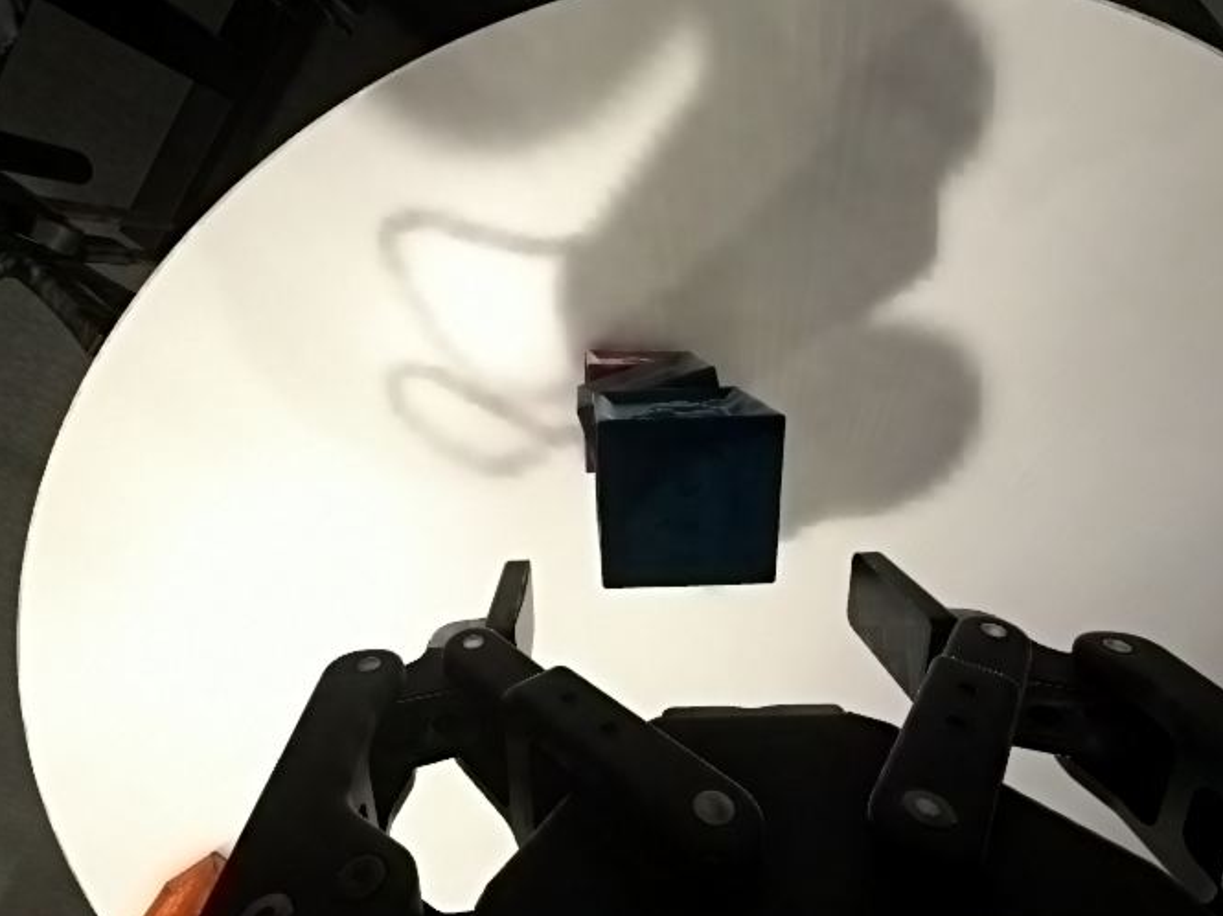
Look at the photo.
For the blue block located at (683, 499), the width is 55 millimetres.
The distance from the camera to the blue block located at (683, 499) is 176 millimetres.
